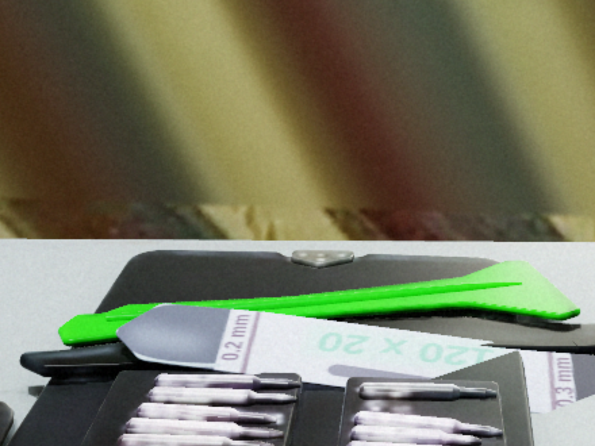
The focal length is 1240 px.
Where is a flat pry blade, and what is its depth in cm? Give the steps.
Position in the image: (164, 327)
Edge pixels: (120, 326), (458, 370)
Size in the image = sqrt((458 - 120)**2 + (370 - 326)**2) = 341 px
Physical size ~ 7.5 cm
Depth = focal length * physical size / size in the image = 1240 * 7.5 / 341 = 27.3 cm
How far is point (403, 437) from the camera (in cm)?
23.6
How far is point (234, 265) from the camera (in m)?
0.334
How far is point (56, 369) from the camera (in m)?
0.264
